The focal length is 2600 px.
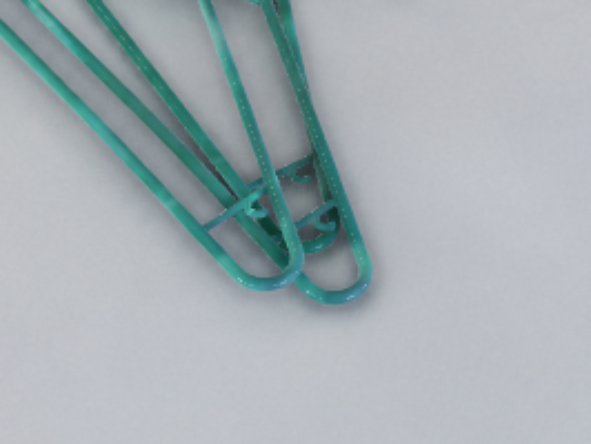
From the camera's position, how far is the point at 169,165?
161.3 cm

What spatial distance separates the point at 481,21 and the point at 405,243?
18.6 centimetres

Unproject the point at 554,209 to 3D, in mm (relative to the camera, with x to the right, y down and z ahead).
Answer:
(159, -7, 1604)

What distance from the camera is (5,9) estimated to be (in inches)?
66.25

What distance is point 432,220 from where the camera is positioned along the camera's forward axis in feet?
5.235

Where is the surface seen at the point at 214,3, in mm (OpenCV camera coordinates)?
(-53, -142, 1692)

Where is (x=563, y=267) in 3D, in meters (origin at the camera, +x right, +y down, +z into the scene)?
(0.162, 0.028, 1.579)

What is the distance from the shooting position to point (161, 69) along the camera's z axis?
1658 mm

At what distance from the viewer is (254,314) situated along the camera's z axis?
5.086 feet

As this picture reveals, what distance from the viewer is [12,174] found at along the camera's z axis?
5.265 ft

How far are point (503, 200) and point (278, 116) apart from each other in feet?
0.498

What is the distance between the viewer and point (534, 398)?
4.995 ft

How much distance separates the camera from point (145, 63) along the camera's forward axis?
1648mm

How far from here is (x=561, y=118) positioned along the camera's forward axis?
5.402 feet
